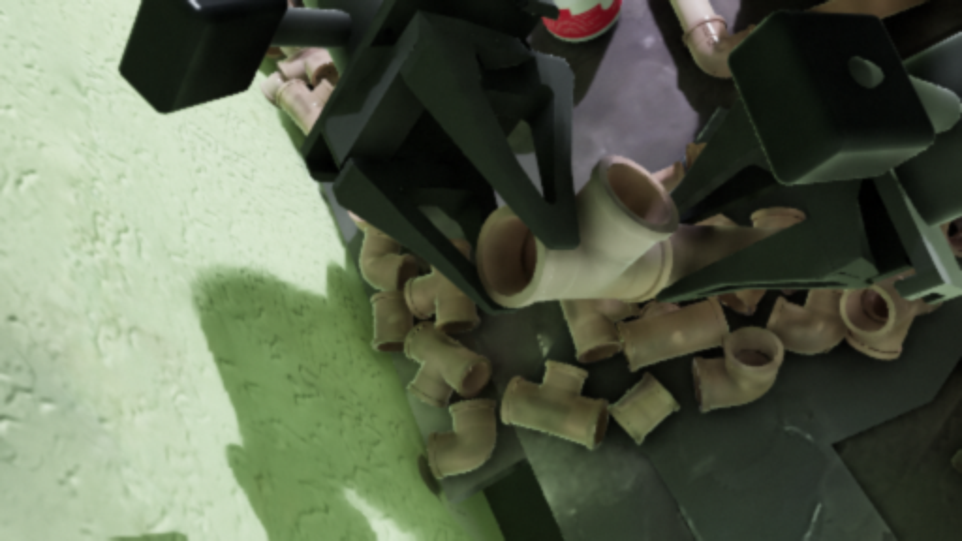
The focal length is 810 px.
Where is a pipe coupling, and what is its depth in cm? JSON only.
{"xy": [637, 410], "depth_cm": 55.2}
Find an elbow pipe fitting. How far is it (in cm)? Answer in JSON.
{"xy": [754, 376], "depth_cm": 51.9}
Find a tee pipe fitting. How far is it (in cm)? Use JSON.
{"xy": [634, 267], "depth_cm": 29.7}
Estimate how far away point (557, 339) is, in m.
0.621
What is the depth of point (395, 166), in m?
0.308
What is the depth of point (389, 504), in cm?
53.6
